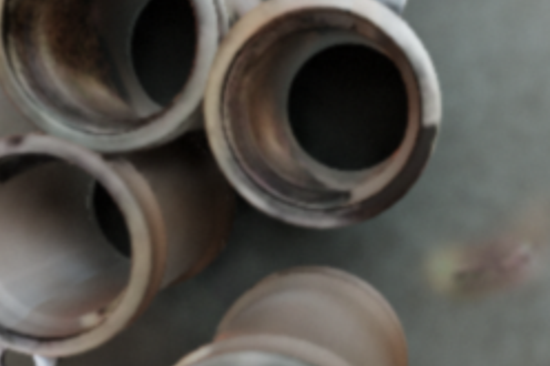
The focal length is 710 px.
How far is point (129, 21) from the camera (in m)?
0.23
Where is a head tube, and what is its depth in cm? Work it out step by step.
Position in the image: (251, 143)
Endpoints: (208, 75), (430, 58)
Apparent size = sqrt((430 - 208)**2 + (75 - 58)**2) = 223 px
Real size ~ 5.2 cm
Distance = focal length * real size / apparent size = 710 * 5.2 / 223 = 16.6 cm
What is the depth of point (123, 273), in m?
0.23
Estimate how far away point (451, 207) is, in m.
0.25
